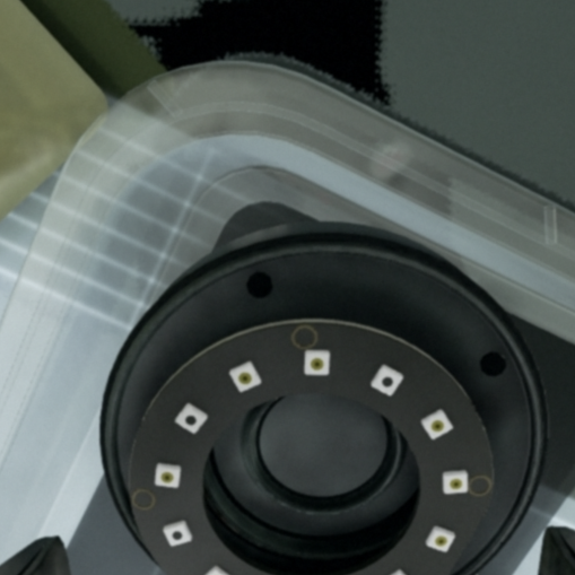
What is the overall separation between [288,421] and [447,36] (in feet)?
0.227

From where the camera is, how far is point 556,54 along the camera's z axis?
11.9 centimetres

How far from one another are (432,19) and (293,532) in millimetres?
90

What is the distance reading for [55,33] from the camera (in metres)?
0.119

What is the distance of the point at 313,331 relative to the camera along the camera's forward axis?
10.3 centimetres

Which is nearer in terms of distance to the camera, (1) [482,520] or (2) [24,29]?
(2) [24,29]

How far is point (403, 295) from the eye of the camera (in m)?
0.108

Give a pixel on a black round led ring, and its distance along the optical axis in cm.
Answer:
(220,380), 10.6 cm

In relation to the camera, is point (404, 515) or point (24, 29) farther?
point (404, 515)

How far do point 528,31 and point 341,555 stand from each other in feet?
0.307

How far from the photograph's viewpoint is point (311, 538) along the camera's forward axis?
0.409 feet

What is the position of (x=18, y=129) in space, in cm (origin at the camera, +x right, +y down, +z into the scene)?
(-2.7, -1.6, 7.4)

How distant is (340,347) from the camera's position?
0.104 m

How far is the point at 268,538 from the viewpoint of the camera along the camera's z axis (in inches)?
4.84

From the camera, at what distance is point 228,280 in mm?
108

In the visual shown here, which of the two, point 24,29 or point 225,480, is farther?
point 225,480

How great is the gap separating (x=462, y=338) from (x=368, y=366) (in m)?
0.016

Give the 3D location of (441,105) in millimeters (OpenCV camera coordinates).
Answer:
(26, -31, 122)
